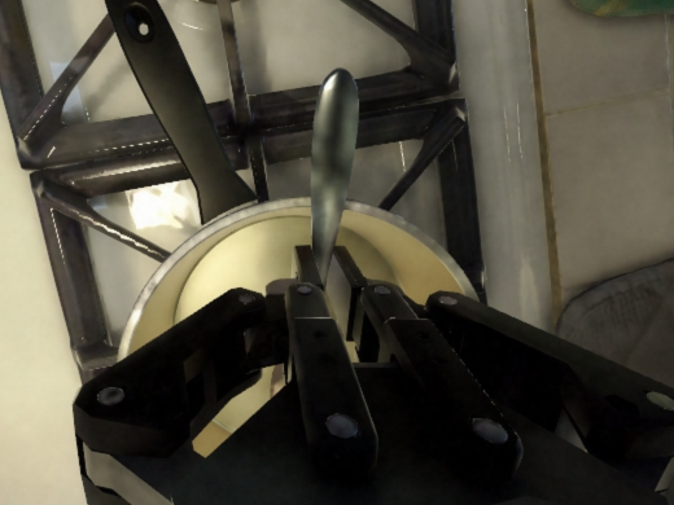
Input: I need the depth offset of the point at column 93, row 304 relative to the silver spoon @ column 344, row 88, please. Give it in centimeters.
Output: 10.4
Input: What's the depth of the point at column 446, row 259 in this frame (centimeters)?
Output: 18.6
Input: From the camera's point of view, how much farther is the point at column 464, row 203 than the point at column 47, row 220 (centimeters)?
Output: 6.3
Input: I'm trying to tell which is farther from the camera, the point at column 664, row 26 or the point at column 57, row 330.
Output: point at column 664, row 26
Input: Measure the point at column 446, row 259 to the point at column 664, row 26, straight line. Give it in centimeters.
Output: 22.0
